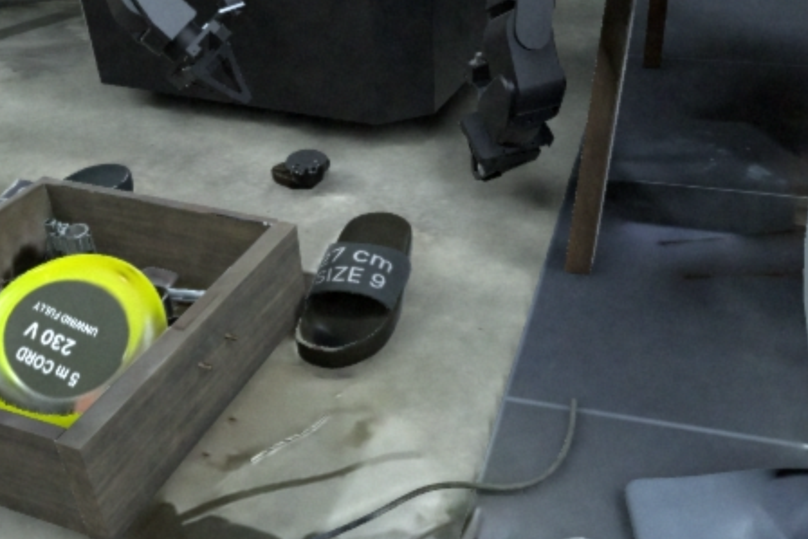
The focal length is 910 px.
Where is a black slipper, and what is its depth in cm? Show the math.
Pixel: (343, 334)
Edges: (315, 277), (403, 306)
Size in pixels = sqrt((403 - 315)^2 + (306 - 277)^2) = 93 px
Actual size ≈ 9.6 cm
Depth = focal length * actual size / size in pixels = 910 * 9.6 / 93 = 93.9 cm
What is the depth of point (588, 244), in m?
0.983
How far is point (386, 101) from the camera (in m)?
1.258
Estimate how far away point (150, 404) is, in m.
0.739
